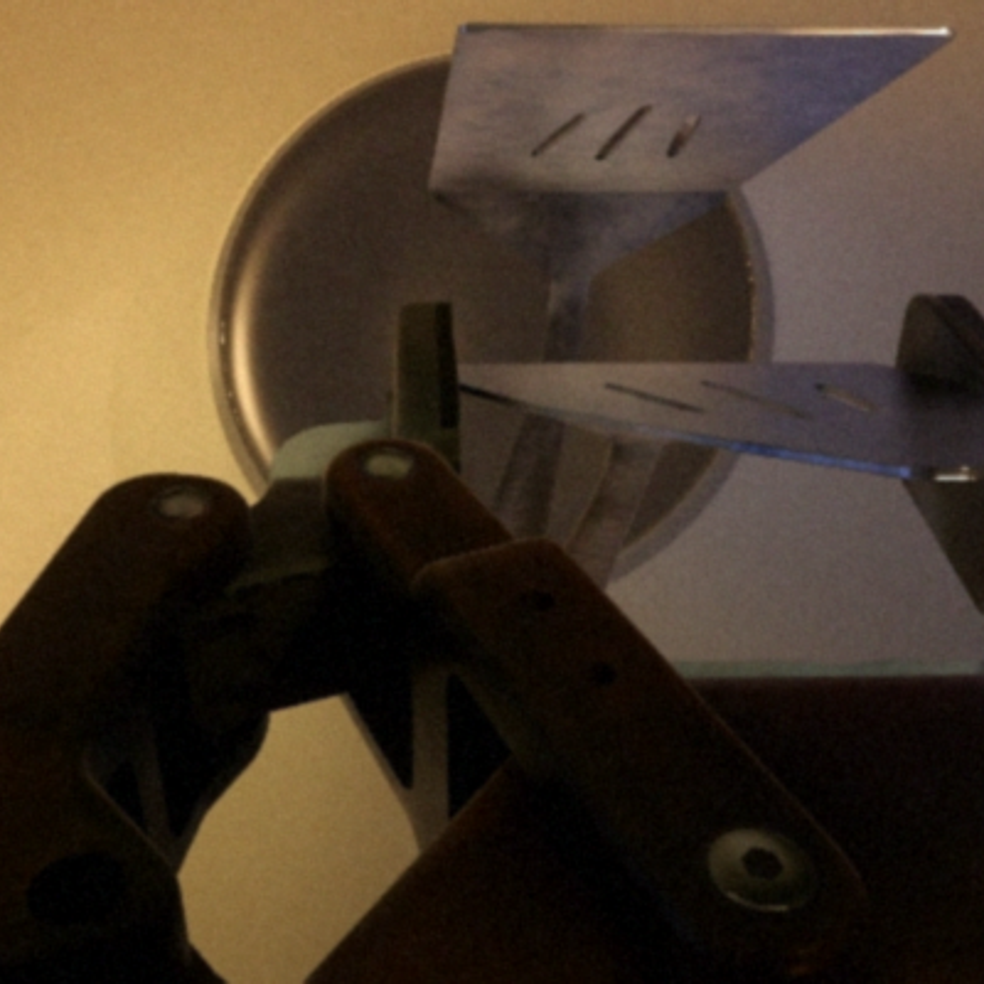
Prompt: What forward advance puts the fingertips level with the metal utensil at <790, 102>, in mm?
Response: 20 millimeters

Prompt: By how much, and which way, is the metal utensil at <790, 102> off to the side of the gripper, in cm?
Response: 1.6 centimeters to the right

